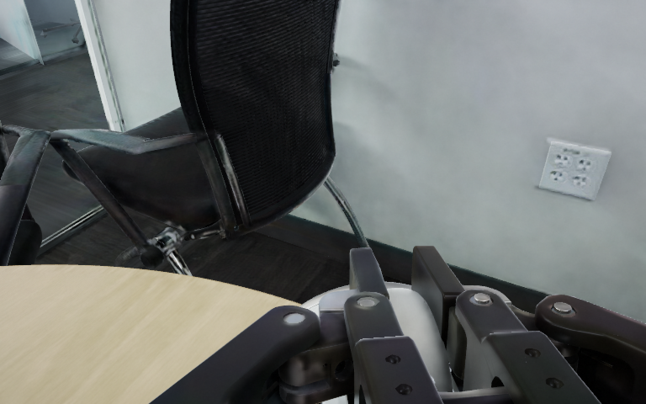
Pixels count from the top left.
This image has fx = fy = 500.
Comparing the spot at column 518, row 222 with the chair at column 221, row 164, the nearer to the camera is the chair at column 221, row 164.
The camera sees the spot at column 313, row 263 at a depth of 153.9 centimetres.
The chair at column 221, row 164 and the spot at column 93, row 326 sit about 53.9 centimetres from each other.
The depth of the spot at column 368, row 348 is 9.8 centimetres.
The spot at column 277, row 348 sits 10.7 centimetres from the camera.
